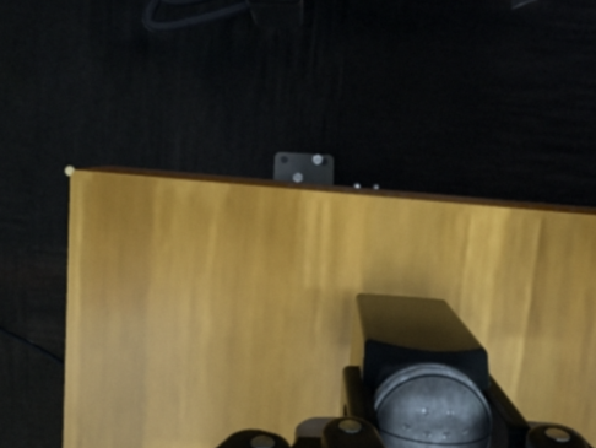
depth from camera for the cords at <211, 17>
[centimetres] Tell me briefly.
The cords at <211, 17> lies at roughly 26.7 centimetres from the camera.
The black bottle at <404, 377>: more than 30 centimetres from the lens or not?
nope
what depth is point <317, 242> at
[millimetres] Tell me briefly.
In camera coordinates, point <317, 242> has a depth of 213 millimetres.
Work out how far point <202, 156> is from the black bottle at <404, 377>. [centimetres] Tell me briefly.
Point <202, 156> and the black bottle at <404, 377> are 82.8 centimetres apart.
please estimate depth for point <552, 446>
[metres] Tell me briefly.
The z-distance from the camera to point <552, 446> is 0.113 metres.
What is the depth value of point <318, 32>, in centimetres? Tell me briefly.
The estimated depth of point <318, 32> from the camera is 90.2 centimetres.
